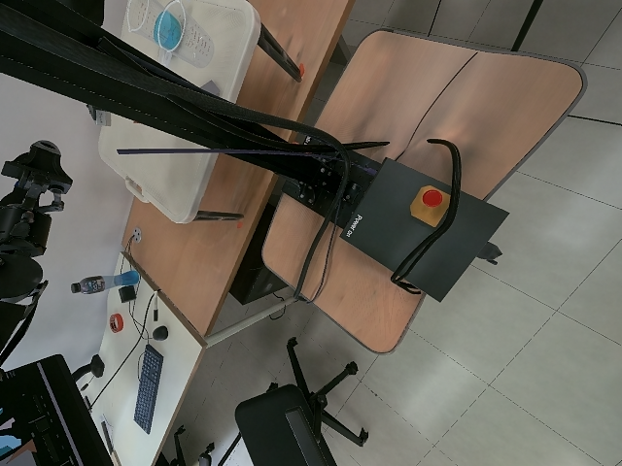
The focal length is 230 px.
Camera distance of the point at 374,221 (cm)?

51.6 cm

How far does the point at 158,332 lie from the point of view of this shot (cm)?

98.6 cm

Of the point at 18,164 and the point at 325,260, which lies nearer to the camera?

The point at 18,164

What's the distance from my viewpoint to the point at 161,110 (cm)?

24.4 cm

